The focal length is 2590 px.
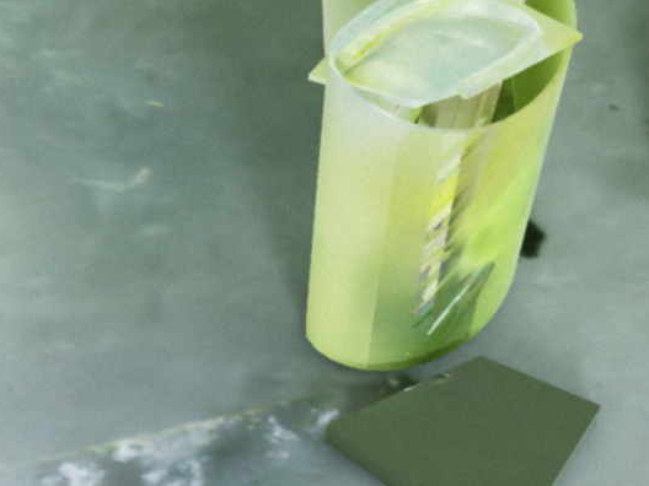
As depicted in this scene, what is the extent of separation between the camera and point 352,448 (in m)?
2.287

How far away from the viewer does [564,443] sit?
2.297 m

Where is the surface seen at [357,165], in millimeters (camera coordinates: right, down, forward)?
(27, -66, 2181)

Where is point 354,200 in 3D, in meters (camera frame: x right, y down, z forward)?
(0.026, -0.036, 2.213)

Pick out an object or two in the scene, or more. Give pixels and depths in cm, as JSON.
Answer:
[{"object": "dark board", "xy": [507, 420], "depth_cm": 231.0}]

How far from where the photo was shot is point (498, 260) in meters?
2.347

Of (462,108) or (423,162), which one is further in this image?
(462,108)

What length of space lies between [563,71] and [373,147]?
0.651ft

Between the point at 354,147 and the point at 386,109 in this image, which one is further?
the point at 386,109

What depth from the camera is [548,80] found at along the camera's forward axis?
2368mm

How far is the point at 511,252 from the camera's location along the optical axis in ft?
7.793

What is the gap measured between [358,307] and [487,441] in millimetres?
164

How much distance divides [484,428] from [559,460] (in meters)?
0.072

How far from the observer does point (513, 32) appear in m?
2.207

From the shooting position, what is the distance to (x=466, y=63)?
7.142 ft

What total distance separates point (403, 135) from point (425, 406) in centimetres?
29.3

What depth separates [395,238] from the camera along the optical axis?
2236 mm

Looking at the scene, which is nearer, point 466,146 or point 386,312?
point 466,146
